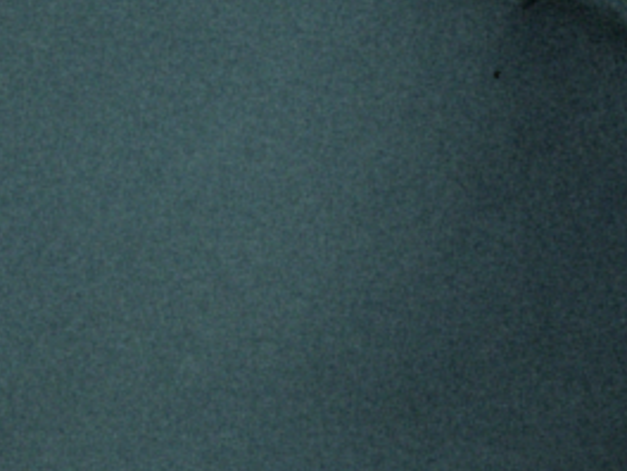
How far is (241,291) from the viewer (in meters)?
0.658

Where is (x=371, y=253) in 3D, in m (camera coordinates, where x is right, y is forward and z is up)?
(0.008, 0.650, -0.002)

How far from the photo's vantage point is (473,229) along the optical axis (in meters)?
0.643

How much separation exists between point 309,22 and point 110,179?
36mm

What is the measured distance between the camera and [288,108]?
26.28 inches

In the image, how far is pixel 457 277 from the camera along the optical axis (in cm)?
64.1

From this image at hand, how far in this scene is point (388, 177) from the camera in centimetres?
65.4

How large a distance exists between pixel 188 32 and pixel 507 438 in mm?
89

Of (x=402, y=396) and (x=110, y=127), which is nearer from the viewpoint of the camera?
(x=402, y=396)

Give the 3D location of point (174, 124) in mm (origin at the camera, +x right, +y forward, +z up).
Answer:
(-19, 676, 15)

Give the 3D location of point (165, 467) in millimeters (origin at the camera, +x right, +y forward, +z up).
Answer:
(-20, 652, -31)

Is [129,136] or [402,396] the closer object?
[402,396]

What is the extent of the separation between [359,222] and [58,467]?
0.053m

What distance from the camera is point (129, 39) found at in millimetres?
687

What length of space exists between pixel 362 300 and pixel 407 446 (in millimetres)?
24

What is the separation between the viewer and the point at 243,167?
66.7 centimetres

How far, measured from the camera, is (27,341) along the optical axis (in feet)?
2.208

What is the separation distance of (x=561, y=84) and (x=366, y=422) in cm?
5.2

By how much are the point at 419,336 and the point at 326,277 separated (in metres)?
0.019

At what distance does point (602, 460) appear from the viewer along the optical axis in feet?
2.026
